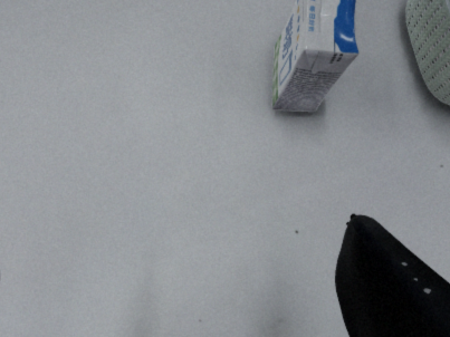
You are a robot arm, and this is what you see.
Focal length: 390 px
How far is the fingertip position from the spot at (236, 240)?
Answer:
The spot at (236, 240) is 238 mm away.
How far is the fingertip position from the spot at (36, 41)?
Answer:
The spot at (36, 41) is 341 mm away.
